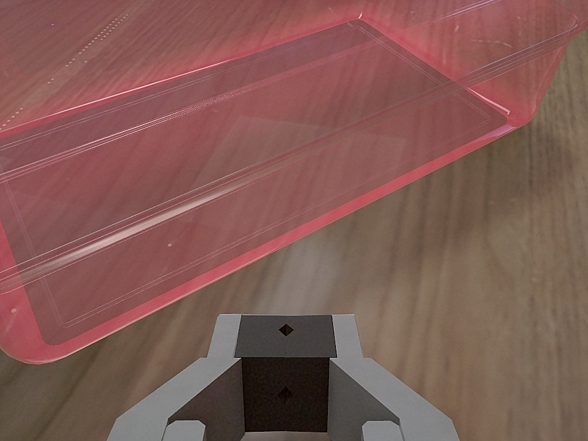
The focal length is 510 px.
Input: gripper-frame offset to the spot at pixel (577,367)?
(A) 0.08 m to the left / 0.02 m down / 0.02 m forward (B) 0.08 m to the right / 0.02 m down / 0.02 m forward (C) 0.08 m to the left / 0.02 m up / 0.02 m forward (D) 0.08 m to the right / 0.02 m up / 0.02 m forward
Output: B
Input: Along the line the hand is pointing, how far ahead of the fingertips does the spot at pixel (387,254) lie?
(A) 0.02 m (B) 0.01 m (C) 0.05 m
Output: C
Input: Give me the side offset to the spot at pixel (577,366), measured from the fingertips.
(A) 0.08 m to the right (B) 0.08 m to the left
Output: A
